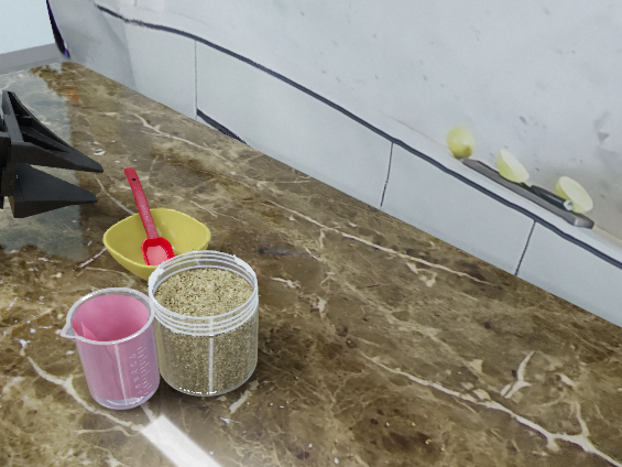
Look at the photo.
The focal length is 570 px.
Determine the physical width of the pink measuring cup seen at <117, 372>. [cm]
5.5 centimetres.
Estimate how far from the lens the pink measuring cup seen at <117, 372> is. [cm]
41.7 centimetres.
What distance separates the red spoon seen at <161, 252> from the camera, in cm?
58.4 centimetres.
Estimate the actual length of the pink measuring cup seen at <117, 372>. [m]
0.094 metres.
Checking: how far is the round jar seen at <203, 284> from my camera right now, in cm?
46.9 centimetres.
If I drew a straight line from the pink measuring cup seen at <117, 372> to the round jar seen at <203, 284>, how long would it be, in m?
0.100 metres.
